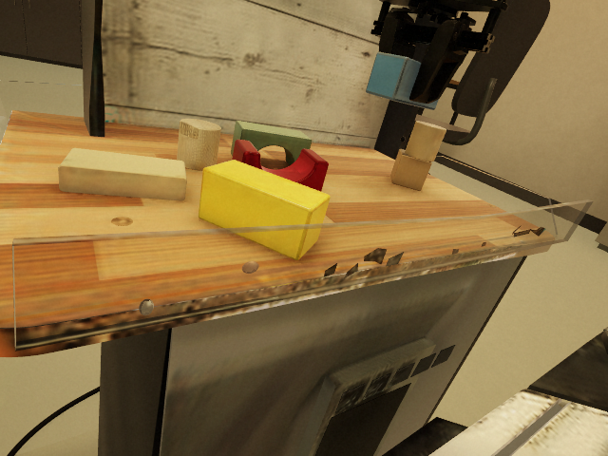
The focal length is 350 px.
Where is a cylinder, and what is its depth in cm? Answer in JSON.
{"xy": [201, 137], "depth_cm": 23.8}
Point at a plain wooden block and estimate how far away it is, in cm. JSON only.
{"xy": [417, 147], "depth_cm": 32.2}
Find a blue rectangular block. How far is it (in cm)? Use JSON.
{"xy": [393, 69], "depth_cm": 24.8}
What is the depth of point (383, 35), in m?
0.271
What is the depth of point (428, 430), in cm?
12.5
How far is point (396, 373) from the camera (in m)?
0.275
